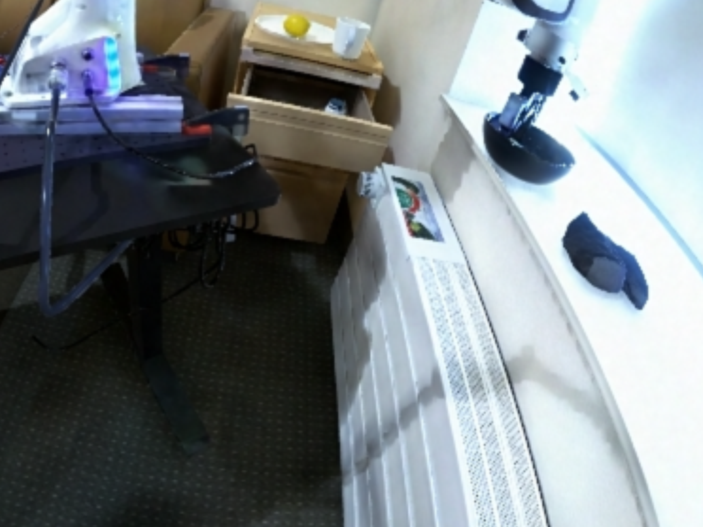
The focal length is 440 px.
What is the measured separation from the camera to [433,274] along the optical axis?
745mm

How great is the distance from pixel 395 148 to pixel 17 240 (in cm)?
106.9

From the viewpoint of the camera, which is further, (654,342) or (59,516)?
(59,516)

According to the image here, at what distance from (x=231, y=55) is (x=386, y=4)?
70.4 cm

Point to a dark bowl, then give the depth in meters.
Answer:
[550, 167], 0.654 meters

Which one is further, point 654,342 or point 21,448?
point 21,448

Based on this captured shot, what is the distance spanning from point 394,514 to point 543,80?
723 mm

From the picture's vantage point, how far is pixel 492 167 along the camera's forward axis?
2.399ft

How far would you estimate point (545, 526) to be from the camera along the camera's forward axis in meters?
0.461

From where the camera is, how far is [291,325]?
134.2 centimetres

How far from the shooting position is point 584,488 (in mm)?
434

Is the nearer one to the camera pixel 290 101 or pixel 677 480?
pixel 677 480

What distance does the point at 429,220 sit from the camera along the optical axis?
86.1cm

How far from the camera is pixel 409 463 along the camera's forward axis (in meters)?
0.620

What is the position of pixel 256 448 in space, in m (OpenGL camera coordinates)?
(-0.224, -0.471, -1.025)

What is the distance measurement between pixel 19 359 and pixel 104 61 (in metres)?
0.909

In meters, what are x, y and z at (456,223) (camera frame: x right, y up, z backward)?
(0.211, 0.076, -0.867)

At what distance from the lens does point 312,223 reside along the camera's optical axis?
1.455 m

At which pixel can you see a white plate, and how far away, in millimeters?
[327, 36], 1206 millimeters

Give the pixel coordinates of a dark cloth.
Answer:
(601, 272)
